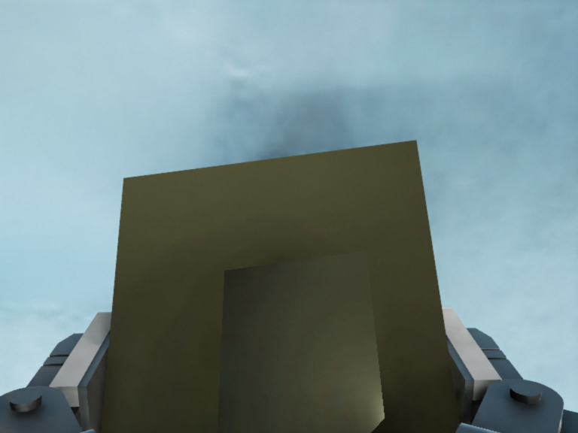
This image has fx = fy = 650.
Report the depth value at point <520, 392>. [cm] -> Estimated at 10.6 cm.
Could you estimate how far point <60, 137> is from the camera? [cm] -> The depth is 20.7 cm.
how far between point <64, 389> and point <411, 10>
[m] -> It's about 0.135 m.
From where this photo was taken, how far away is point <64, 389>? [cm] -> 11.3 cm or so.
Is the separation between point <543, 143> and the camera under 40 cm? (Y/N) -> Y
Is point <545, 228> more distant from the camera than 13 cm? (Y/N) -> Y
